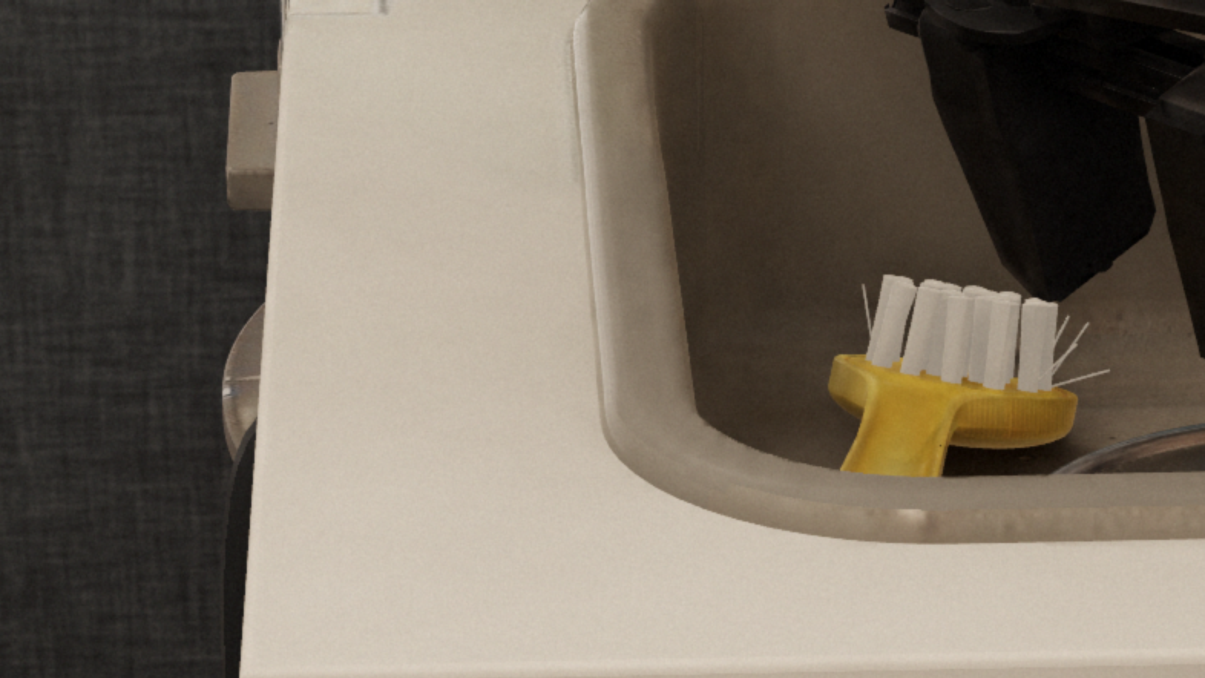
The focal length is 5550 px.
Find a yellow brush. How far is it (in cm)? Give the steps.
Location: (975, 378)
Endpoints: (832, 369), (1077, 396)
Apparent span = √((1077 − 832)² + (396 − 369)²) = 246 px
True span ≈ 4.1 cm
Depth = focal length × true span / apparent span = 5550 × 4.1 / 246 = 92.5 cm
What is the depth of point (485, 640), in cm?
69.0
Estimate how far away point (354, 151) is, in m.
0.860
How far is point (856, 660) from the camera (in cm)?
68.5
